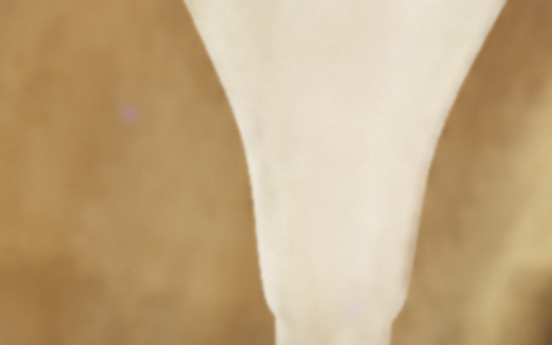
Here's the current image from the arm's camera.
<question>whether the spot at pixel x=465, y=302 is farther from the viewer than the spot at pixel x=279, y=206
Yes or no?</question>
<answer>Yes</answer>
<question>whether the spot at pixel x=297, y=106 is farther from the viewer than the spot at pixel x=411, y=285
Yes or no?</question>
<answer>No</answer>
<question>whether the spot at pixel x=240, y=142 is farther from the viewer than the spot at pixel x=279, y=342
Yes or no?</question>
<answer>Yes</answer>
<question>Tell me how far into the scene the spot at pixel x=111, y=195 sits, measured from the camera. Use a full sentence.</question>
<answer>The camera is separated from the spot at pixel x=111, y=195 by 18.1 cm.</answer>
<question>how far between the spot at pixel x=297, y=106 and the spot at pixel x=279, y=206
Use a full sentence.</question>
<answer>As the crow flies, the spot at pixel x=297, y=106 to the spot at pixel x=279, y=206 is 1.1 cm.</answer>
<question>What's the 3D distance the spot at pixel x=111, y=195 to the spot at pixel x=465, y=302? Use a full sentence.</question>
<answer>Between the spot at pixel x=111, y=195 and the spot at pixel x=465, y=302, the distance is 6.9 cm.</answer>
